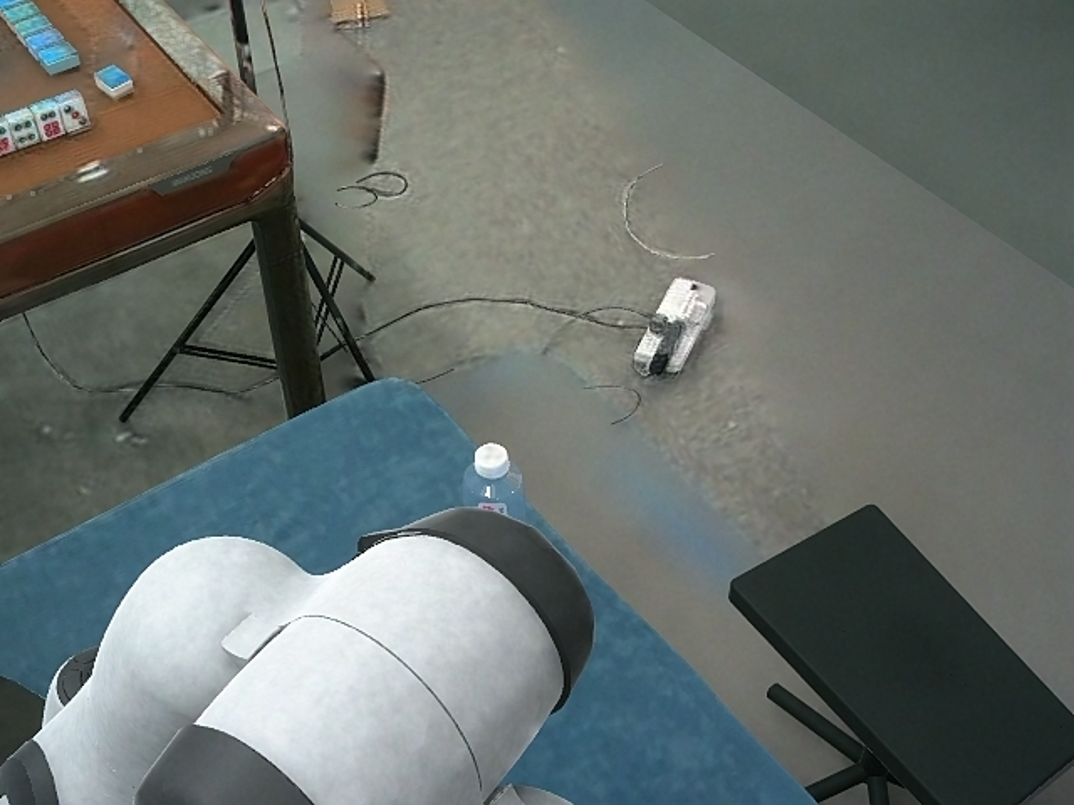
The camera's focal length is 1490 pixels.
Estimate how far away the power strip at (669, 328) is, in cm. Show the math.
Real span ≈ 9.1 cm
Opposite edges: (651, 319), (694, 341)
Span in the image = √((694 − 651)² + (341 − 319)²) = 48 px
Distance from the camera = focal length × real span / span in the image = 1490 × 9.1 / 48 = 282.5 cm
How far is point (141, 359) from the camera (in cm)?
280.1
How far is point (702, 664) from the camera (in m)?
2.347
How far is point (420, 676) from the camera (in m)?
0.583
